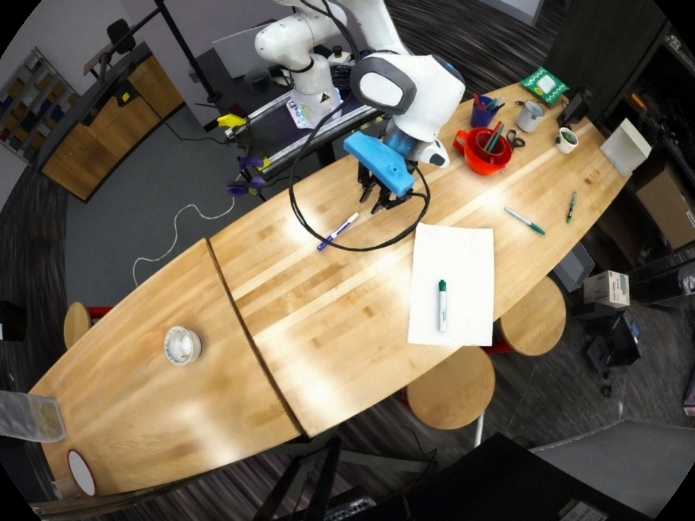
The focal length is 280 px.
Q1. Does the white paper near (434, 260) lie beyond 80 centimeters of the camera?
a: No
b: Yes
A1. a

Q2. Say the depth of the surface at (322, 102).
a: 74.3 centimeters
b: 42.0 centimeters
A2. a

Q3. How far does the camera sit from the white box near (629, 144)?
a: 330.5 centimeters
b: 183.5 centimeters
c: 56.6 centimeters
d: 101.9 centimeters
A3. c

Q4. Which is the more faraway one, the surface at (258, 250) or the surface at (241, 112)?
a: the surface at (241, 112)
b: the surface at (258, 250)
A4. a

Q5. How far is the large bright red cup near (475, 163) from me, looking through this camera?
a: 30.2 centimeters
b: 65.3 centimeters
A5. b

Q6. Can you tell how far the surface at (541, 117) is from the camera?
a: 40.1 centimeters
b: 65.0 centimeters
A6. b

